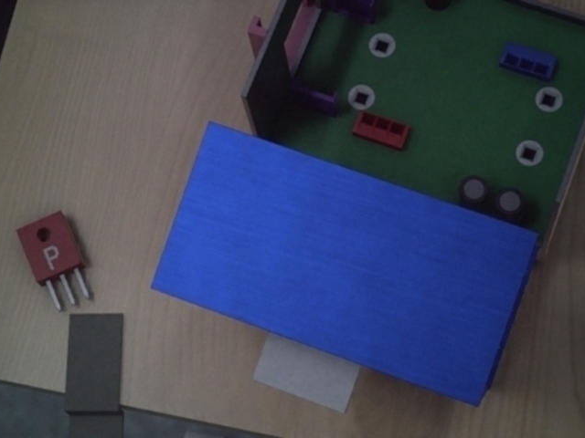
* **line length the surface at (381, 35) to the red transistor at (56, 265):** 21.3 cm.
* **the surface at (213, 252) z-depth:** 64.8 cm.
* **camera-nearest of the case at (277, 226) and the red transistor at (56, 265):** The case.
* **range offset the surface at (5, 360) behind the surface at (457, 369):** 15.6 cm.
